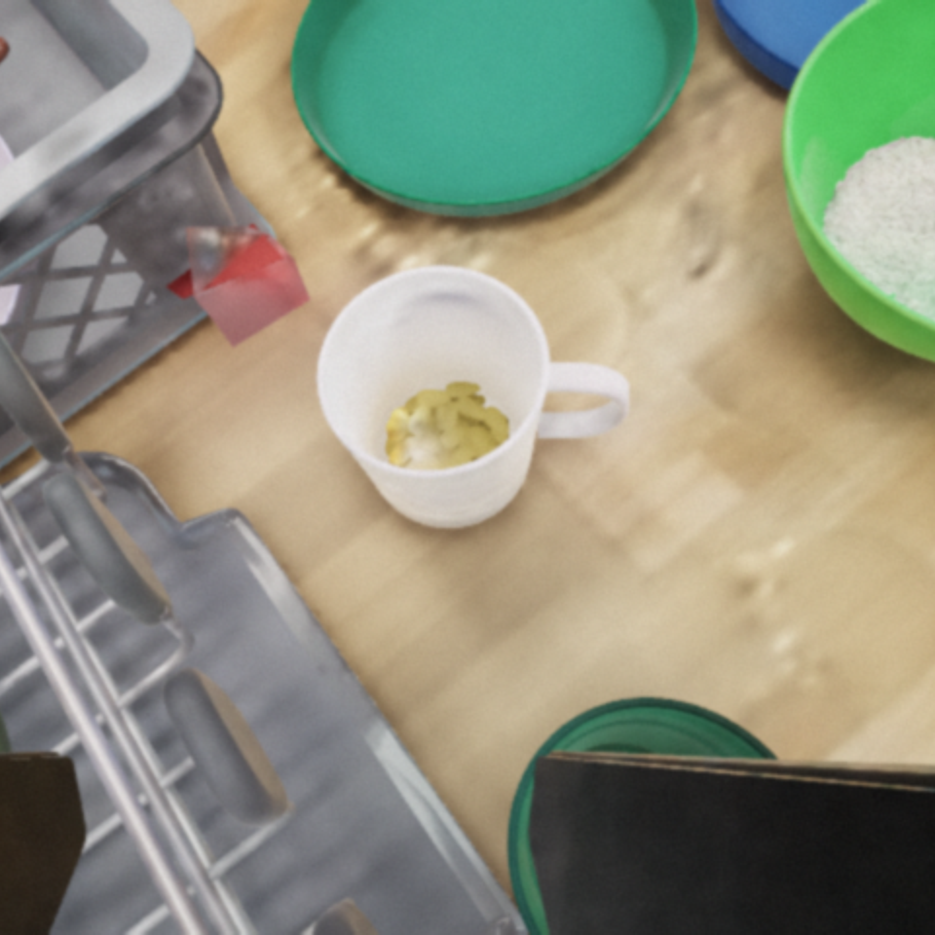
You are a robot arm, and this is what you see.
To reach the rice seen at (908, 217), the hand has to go right.
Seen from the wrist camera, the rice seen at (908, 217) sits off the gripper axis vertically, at 1.3 inches up.
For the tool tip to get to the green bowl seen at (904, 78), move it 8.4 inches to the right, 3.3 inches up and 10.8 inches forward.
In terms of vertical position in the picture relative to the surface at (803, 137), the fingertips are further down.
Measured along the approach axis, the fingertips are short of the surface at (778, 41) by 13.5 inches.
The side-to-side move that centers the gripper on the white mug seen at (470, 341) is 1.7 inches to the right.
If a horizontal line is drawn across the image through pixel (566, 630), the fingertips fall below it.
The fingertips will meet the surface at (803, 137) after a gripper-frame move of 6.5 inches to the right, 2.5 inches up and 9.9 inches forward.
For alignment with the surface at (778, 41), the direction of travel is right.
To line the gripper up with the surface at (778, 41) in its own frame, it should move 7.6 inches to the right and 4.0 inches up.
